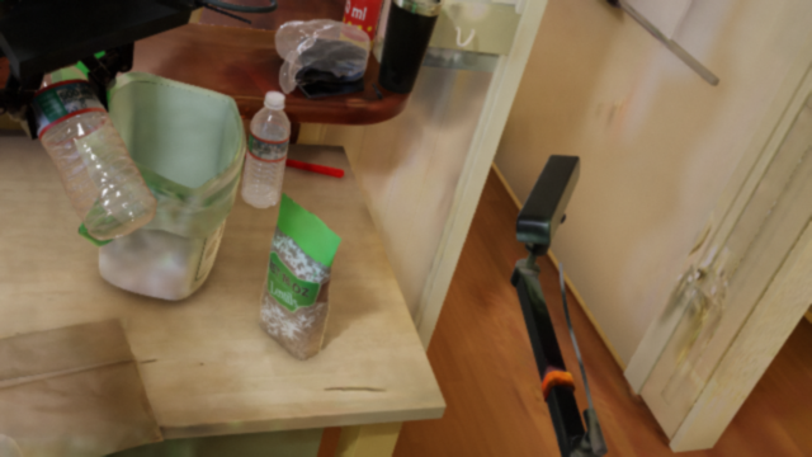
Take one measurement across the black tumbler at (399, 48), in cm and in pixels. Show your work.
Physical size: about 7.5 cm
Endpoints: (383, 44), (424, 54)
Size in pixels = sqrt((424 - 383)^2 + (54 - 44)^2) = 42 px
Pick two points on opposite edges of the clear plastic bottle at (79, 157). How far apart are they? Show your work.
Physical size: about 6.2 cm
Endpoints: (57, 171), (120, 135)
Size in pixels = sqrt((120 - 57)^2 + (171 - 135)^2) = 73 px
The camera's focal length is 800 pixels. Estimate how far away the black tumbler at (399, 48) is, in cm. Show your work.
Depth = focal length * physical size / size in pixels = 800 * 7.5 / 42 = 142.9 cm
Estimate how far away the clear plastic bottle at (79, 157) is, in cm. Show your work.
Depth = focal length * physical size / size in pixels = 800 * 6.2 / 73 = 67.9 cm
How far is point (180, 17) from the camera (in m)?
0.610
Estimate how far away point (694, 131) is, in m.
2.302
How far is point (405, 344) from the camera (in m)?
1.151
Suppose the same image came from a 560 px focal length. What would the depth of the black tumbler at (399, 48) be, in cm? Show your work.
Depth = focal length * physical size / size in pixels = 560 * 7.5 / 42 = 100.0 cm
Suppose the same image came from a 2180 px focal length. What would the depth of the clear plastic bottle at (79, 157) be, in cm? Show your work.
Depth = focal length * physical size / size in pixels = 2180 * 6.2 / 73 = 185.2 cm
